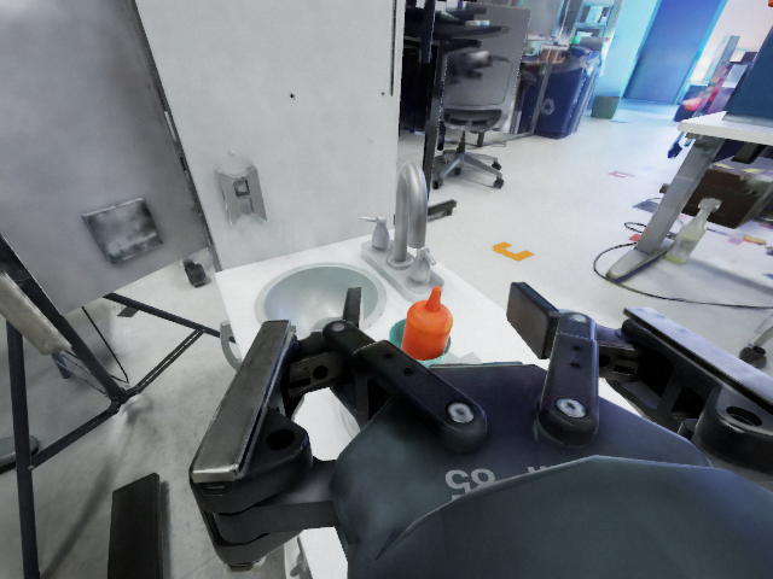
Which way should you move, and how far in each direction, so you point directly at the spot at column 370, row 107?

left 1.3 inches, then up 4.8 inches

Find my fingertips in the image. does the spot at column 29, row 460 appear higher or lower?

lower

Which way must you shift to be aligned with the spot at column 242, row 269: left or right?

left

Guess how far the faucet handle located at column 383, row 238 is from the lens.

18.7 inches

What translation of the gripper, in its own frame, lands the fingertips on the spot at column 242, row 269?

left 8.7 inches, then down 3.5 inches, then forward 11.3 inches

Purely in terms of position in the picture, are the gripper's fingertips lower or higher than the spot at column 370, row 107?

lower

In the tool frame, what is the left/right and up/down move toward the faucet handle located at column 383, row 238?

left 0.6 inches, then down 2.0 inches

